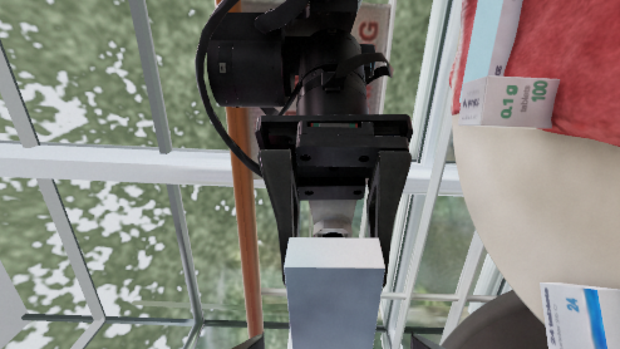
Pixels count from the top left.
1. up/down in my cam frame to face the small white box at 503,106
Use a full sentence.
To point straight at the small white box at 503,106, the robot's hand shifts in its camera picture up.
2. In the gripper's frame, what is the left/right and up/down move toward the surface at 339,69? Use a full sentence.
The horizontal and vertical correction to target the surface at 339,69 is 0.2 centimeters to the right and 16.8 centimeters up.
3. Must the end effector translate rightward to align with the small white box at 503,106? (yes/no)
yes
4. how far is the surface at 566,101 off the gripper line vertically in the hand cam
Use a full sentence.
The TCP, moving up or down in the tool frame to center on the surface at 566,101, needs to go 15.6 centimeters up.
